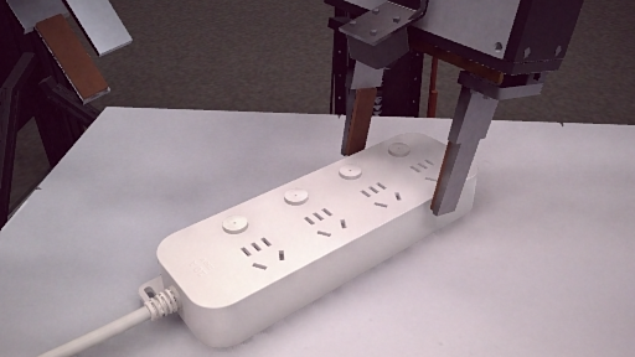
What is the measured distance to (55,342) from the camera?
30.7 cm

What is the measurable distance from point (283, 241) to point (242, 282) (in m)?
0.036

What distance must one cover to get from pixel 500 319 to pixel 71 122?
1.446 m

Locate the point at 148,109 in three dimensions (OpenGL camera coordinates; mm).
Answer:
(-148, 60, -518)

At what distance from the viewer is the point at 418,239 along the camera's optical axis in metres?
0.364

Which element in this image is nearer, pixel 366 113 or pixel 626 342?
pixel 626 342

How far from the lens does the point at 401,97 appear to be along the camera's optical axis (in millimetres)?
994

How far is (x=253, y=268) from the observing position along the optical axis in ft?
1.002

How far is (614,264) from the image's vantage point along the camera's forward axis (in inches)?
13.64

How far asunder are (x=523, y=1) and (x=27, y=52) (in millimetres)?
1395

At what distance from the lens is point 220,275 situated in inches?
11.87

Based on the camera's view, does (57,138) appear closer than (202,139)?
No

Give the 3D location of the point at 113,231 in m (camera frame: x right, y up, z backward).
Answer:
(-0.131, -0.034, -0.381)

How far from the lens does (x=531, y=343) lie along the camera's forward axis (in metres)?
0.300

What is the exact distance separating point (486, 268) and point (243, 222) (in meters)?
0.143

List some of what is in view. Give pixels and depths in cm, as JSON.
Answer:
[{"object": "white power strip", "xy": [367, 203], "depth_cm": 34.9}, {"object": "white power cord", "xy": [78, 342], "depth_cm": 28.1}]

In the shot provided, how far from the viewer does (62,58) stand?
0.313 m

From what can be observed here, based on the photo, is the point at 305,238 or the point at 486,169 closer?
the point at 305,238
